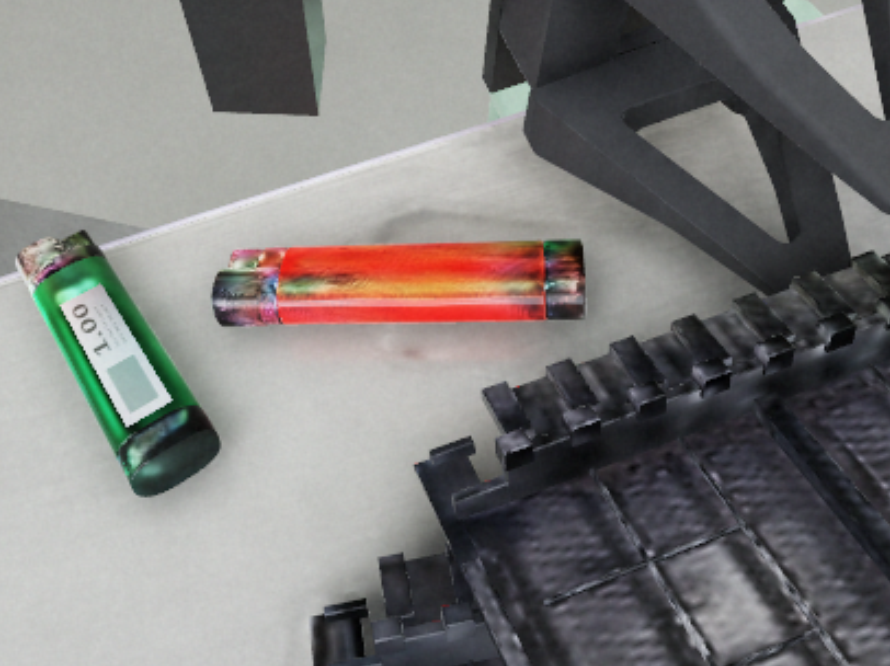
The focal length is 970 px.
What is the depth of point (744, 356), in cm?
16.8
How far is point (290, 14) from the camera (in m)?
0.189
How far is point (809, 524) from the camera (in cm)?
15.6
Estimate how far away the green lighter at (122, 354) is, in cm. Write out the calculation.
Real size ≈ 2.0 cm
Opposite edges: (74, 380), (157, 336)
Apparent size = sqrt((157 - 74)^2 + (380 - 336)^2) = 94 px
Distance from the camera = focal length * real size / apparent size = 970 * 2.0 / 94 = 20.6 cm
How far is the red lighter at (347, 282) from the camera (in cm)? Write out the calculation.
Real size ≈ 8.5 cm
Opposite edges: (212, 285), (584, 279)
Apparent size = sqrt((584 - 212)^2 + (285 - 279)^2) = 372 px
Distance from the camera = focal length * real size / apparent size = 970 * 8.5 / 372 = 22.2 cm
